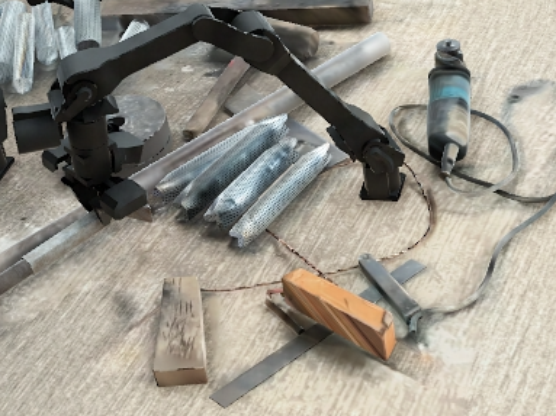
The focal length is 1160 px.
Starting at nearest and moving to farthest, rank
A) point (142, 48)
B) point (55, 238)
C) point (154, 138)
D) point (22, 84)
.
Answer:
point (142, 48) < point (55, 238) < point (154, 138) < point (22, 84)

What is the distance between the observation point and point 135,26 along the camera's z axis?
2.35 meters

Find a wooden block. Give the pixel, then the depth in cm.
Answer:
(179,296), 168.0 cm

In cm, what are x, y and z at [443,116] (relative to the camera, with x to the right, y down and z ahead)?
(26.7, -14.7, 187.3)

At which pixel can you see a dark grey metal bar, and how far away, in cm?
(224, 394), 155.1 cm

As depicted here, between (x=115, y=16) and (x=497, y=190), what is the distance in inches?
39.03

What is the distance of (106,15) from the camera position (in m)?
2.42

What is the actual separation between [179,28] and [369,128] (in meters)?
0.34

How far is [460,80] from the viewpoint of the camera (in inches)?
77.03

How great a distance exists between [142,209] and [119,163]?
90 millimetres

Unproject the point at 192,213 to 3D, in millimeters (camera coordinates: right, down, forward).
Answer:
(-139, 9, 1866)

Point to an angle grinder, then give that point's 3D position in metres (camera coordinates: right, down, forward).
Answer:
(443, 123), at (0.264, -0.135, 1.858)

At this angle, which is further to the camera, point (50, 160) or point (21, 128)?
point (50, 160)

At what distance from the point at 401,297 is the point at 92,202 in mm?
466

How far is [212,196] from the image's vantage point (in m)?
1.87

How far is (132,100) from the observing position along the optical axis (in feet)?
6.84

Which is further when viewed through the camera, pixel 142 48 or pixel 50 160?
pixel 50 160

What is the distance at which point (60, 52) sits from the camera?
7.675 feet

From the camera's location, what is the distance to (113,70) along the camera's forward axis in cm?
157.3

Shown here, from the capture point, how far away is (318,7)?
2.30 m

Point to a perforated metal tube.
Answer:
(219, 179)
